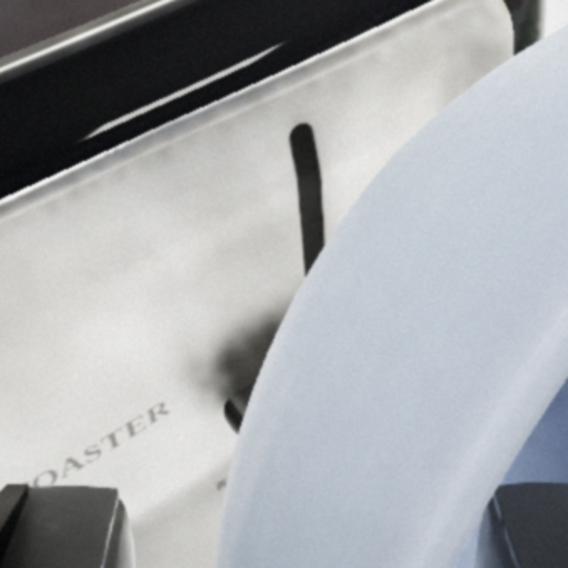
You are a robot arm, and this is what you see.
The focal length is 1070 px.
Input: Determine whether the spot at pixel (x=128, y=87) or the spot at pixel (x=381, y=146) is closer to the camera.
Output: The spot at pixel (x=128, y=87).
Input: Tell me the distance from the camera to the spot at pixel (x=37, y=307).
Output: 190 mm.
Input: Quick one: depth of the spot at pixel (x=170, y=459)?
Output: 237 mm.
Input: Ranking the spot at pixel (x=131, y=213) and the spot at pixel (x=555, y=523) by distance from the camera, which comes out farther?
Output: The spot at pixel (x=131, y=213).
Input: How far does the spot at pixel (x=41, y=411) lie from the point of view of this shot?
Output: 205 mm.
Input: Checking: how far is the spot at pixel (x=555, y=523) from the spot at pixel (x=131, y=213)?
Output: 103 mm.
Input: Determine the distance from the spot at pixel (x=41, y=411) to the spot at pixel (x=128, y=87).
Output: 67 mm.
